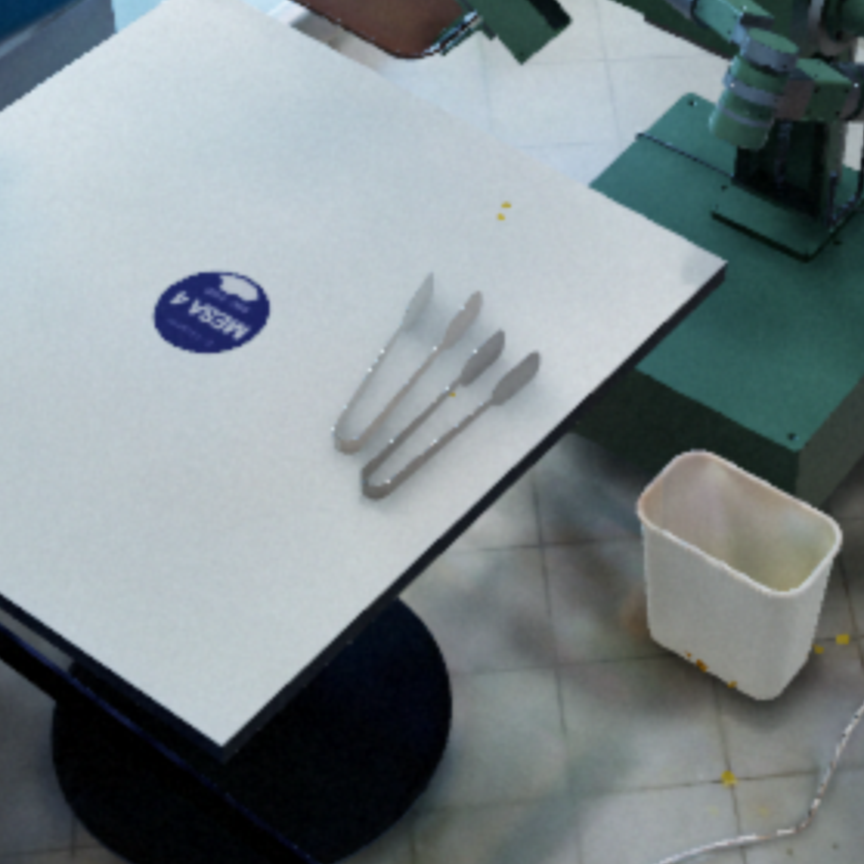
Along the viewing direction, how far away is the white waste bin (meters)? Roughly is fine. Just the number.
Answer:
3.4
